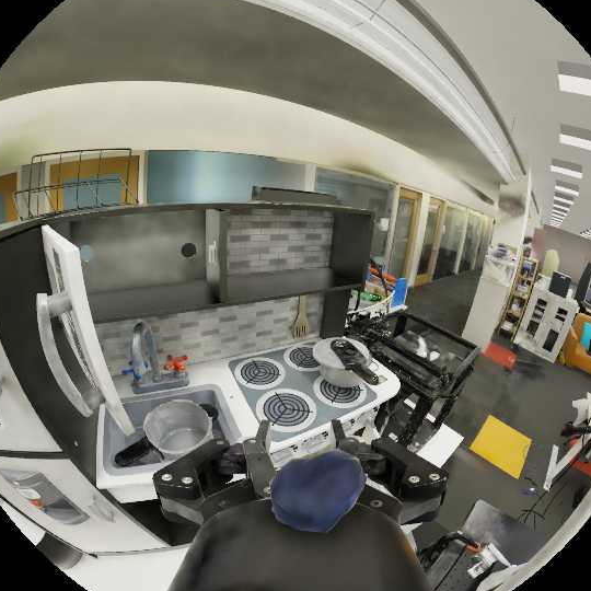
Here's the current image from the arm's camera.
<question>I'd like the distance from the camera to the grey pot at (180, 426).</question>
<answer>45.3 cm</answer>
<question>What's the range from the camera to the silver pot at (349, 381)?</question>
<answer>51.9 cm</answer>
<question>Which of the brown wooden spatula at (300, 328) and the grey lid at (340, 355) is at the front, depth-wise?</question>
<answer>the grey lid</answer>
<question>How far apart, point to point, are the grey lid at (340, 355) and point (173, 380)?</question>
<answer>35.6 cm</answer>
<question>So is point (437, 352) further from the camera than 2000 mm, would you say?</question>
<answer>no</answer>
